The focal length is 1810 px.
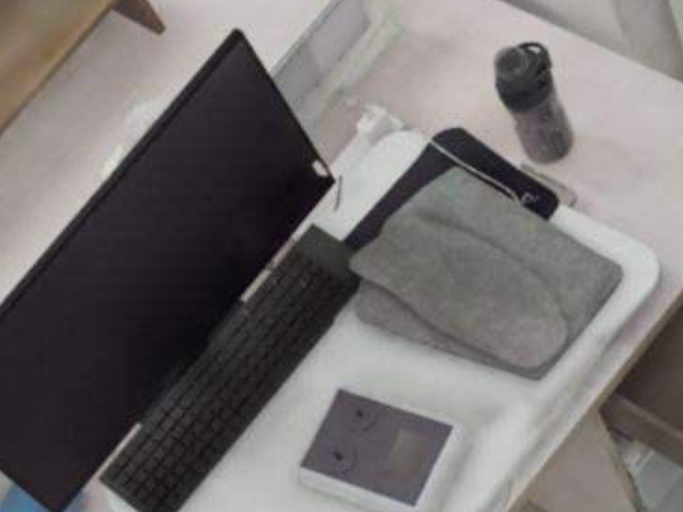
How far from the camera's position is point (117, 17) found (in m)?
2.834

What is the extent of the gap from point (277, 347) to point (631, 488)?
1.867ft

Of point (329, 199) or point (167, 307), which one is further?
point (329, 199)

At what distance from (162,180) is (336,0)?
515 mm

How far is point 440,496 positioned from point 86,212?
0.537m

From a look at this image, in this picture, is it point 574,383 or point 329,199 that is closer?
point 574,383

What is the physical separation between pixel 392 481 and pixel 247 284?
13.13 inches

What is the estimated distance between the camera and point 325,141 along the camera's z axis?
257.3 centimetres

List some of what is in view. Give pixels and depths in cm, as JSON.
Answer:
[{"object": "dark grey bottle", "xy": [537, 127], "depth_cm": 235.8}, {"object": "keyboard", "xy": [145, 481], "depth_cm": 228.2}, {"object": "black monitor", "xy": [30, 401], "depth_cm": 208.9}]

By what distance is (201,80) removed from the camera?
206.5 cm

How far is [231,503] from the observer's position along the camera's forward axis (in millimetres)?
2250

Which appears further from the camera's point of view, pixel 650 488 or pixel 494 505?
pixel 650 488

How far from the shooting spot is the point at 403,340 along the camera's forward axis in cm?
229.2

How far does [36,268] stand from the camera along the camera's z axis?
6.584 feet

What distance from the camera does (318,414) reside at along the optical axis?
2.276m

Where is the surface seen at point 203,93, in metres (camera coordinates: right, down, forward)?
(-0.158, -0.186, 2.076)

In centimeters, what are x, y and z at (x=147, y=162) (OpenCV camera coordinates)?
(-22.1, -10.7, 205.7)

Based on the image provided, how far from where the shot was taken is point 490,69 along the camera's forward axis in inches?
100.14
